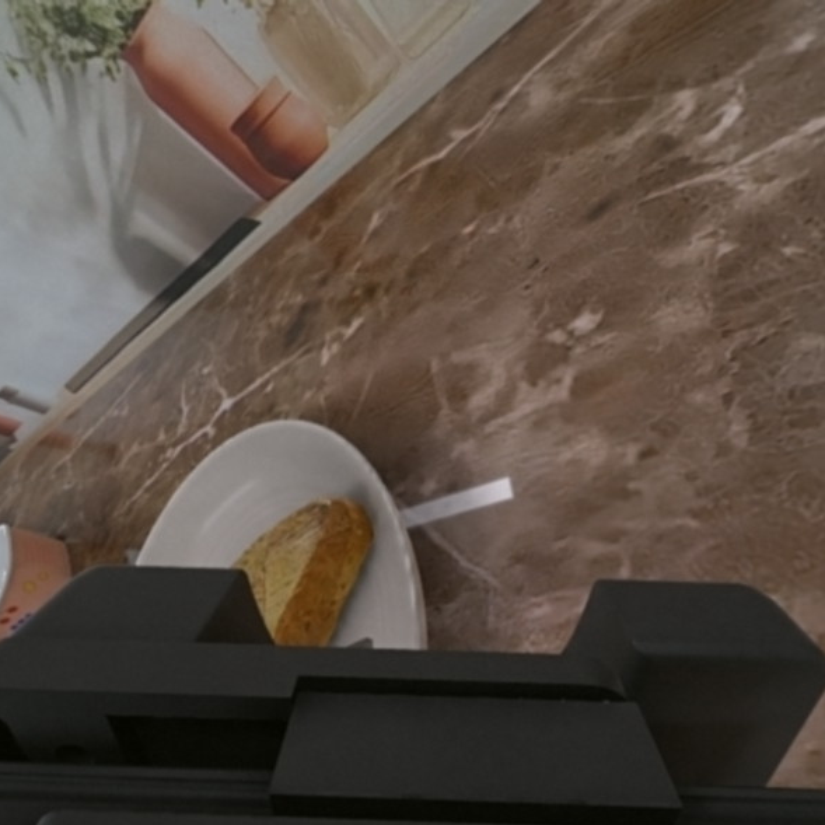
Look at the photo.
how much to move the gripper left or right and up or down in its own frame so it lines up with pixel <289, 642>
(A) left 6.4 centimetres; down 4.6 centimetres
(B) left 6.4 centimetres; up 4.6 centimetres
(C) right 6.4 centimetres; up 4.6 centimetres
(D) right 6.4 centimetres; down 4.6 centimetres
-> (A) left 6.4 centimetres; down 4.6 centimetres
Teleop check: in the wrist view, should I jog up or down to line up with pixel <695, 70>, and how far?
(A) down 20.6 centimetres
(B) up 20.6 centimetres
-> (B) up 20.6 centimetres
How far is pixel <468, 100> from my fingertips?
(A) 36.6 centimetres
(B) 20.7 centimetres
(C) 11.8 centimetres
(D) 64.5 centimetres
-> (A) 36.6 centimetres
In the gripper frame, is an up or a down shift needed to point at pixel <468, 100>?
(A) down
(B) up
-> (B) up
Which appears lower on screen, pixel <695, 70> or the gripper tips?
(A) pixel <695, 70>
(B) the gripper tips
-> (B) the gripper tips
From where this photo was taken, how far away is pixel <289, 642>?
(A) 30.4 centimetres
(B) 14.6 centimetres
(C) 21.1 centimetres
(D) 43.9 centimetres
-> (C) 21.1 centimetres
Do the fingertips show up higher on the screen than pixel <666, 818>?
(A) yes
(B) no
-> (A) yes
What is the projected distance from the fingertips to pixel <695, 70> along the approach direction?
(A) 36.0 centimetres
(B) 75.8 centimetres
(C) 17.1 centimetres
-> (C) 17.1 centimetres
